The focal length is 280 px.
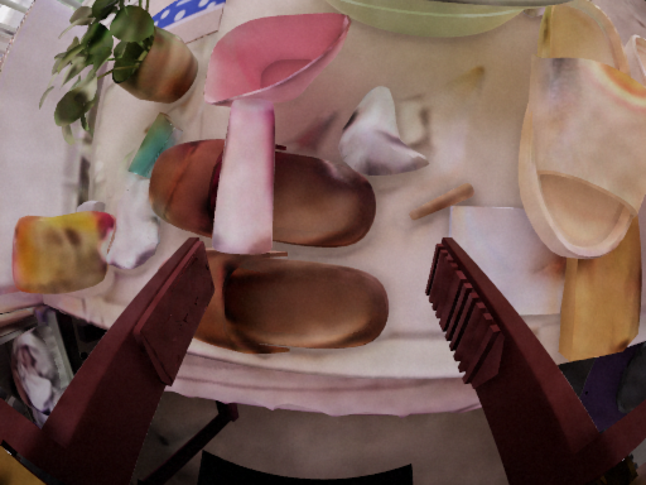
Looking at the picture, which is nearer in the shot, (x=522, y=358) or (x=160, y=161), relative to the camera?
(x=522, y=358)

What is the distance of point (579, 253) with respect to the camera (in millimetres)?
142

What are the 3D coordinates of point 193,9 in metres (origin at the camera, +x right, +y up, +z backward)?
(-0.206, 0.370, -0.300)

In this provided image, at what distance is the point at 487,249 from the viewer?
0.695ft

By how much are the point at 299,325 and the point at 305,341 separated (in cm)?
1.7

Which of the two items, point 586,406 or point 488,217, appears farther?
point 586,406

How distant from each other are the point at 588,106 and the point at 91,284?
57.2cm

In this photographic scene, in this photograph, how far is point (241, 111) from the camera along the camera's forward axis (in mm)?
175

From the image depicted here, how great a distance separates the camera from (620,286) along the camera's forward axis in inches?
6.12

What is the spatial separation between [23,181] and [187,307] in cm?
44.3

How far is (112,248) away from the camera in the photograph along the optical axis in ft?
1.040

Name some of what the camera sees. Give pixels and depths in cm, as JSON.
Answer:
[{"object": "pink scoop", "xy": [279, 54], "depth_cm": 25.4}, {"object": "yellow bag", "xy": [42, 264], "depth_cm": 23.3}, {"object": "beige slipper", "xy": [587, 113], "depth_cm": 10.8}, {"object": "potted plant", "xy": [165, 67], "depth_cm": 24.5}]

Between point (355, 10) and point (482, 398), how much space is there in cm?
30.0

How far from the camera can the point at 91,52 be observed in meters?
0.146

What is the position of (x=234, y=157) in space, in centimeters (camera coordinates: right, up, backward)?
(-5.9, 5.7, -17.4)

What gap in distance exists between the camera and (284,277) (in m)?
0.259

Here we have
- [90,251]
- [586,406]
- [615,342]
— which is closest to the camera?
[615,342]

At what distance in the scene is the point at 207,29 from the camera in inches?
11.48
